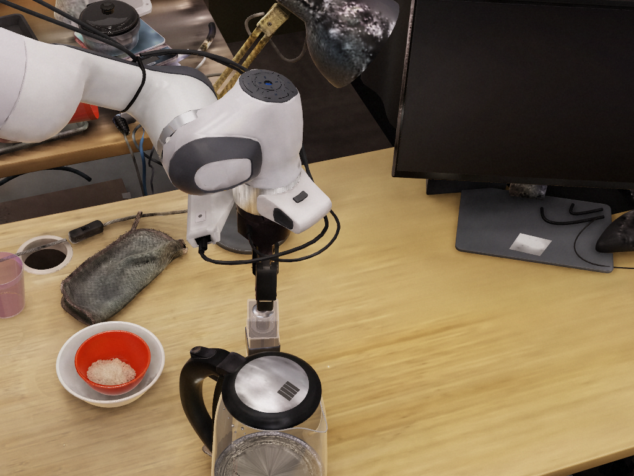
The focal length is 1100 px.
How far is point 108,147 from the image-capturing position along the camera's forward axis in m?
2.206

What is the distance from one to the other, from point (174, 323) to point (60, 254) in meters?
1.199

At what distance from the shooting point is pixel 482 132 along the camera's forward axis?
1.772m

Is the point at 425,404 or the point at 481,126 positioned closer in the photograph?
the point at 425,404

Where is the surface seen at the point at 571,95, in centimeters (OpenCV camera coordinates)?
(39.8, -22.2, 172.2)

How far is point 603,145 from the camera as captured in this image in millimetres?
1783

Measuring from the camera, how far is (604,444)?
1.612 m

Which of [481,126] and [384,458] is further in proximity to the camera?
[481,126]

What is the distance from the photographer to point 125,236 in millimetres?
1859

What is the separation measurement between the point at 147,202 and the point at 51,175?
127.0cm

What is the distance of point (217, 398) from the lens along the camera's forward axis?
1.424 m

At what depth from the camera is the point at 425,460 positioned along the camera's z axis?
1.576 metres

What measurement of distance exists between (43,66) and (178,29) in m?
1.419

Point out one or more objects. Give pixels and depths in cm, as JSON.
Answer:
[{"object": "orange bowl", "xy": [93, 349], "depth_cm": 165.0}, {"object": "clear glass kettle", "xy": [254, 427], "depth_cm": 132.5}, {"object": "desk lamp", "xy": [338, 53], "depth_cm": 155.1}, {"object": "grey cloth", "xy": [112, 272], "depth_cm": 179.0}]

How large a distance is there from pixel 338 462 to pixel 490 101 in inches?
24.00

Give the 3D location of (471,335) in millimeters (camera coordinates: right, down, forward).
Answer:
(247, 156, 1758)

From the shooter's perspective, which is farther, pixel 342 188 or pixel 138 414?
pixel 342 188

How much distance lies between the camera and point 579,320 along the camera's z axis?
5.882 feet
